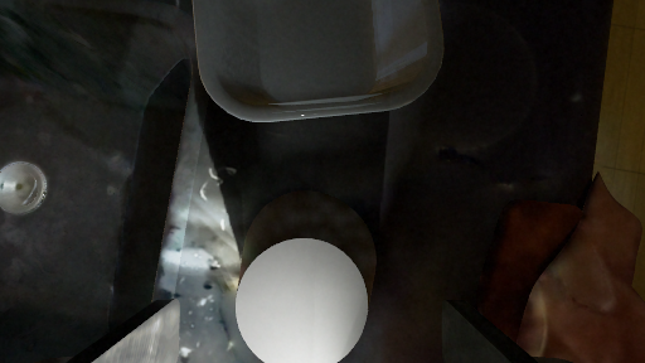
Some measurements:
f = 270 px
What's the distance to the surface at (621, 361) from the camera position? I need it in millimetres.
about 121 mm

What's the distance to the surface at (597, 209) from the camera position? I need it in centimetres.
about 15.9 cm

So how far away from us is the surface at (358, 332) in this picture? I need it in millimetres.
about 115 mm

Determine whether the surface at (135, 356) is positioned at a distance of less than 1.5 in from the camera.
no

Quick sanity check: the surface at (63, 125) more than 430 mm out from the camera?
no

